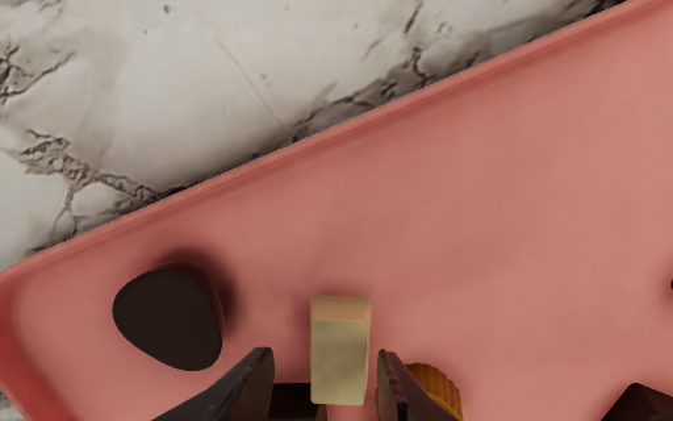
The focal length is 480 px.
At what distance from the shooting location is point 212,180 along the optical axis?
0.137 meters

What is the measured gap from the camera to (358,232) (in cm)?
15.3

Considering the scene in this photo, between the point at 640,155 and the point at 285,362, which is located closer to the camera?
the point at 640,155

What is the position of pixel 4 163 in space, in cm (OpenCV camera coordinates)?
(-10.8, -1.5, 15.5)

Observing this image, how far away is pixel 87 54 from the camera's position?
142mm

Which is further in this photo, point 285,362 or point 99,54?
point 285,362

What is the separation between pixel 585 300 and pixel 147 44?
160 mm

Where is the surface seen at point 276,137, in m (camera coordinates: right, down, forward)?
(-0.019, -0.023, 0.148)

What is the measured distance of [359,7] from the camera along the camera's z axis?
0.438 ft

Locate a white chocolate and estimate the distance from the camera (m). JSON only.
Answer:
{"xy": [329, 316], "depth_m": 0.152}

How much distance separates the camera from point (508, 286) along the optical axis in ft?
0.515

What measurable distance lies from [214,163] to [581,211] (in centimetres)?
11.5

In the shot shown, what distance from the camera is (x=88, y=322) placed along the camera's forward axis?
0.562 feet

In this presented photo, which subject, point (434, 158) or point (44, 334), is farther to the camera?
point (44, 334)

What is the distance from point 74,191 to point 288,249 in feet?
0.241

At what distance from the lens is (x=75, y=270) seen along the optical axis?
16.4cm

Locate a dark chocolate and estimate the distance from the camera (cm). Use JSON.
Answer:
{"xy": [163, 317], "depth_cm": 15.2}

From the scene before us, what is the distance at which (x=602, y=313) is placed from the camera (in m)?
0.159
